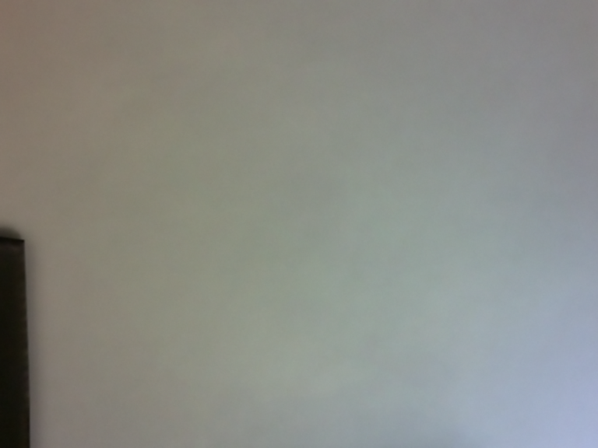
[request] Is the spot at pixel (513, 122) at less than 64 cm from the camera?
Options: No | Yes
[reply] Yes
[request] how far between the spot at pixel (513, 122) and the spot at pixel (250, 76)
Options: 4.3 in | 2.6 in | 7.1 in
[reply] 4.3 in
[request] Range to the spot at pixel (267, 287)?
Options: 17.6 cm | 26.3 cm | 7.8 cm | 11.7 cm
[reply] 26.3 cm
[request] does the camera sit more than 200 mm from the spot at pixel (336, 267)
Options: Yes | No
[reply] Yes
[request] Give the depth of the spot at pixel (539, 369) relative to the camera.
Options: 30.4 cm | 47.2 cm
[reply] 30.4 cm
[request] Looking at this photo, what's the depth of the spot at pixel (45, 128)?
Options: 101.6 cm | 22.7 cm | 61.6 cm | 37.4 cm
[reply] 22.7 cm
